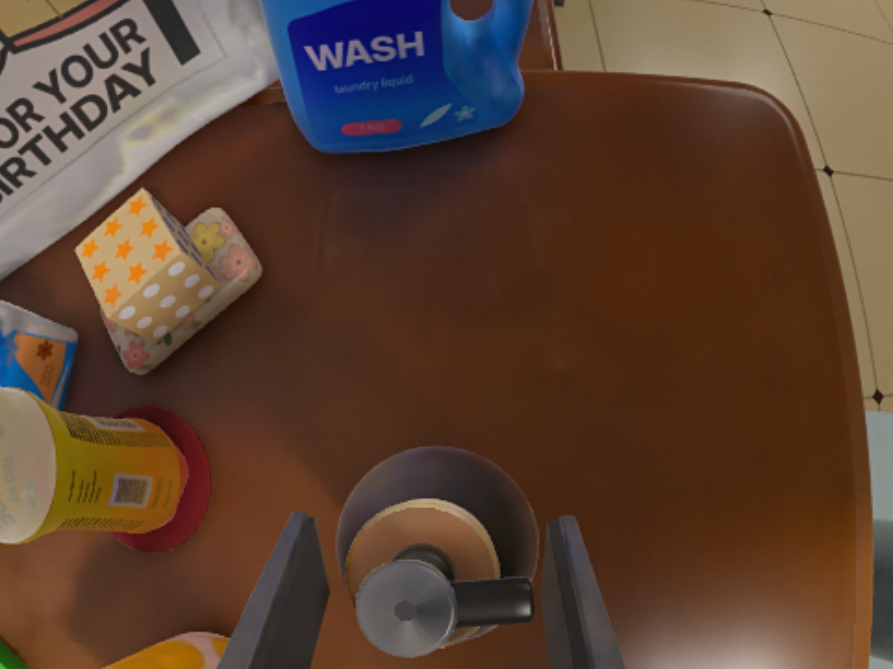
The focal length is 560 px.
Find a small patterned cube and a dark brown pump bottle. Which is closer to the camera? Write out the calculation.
Small patterned cube: pixel (138, 245), depth ~ 25.9 cm
Dark brown pump bottle: pixel (432, 495), depth ~ 16.6 cm
Depths: 16.6 < 25.9
Answer: dark brown pump bottle
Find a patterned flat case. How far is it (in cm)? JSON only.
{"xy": [226, 267], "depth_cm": 31.3}
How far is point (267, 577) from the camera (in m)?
0.112
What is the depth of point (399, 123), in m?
0.323
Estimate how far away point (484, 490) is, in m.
0.175
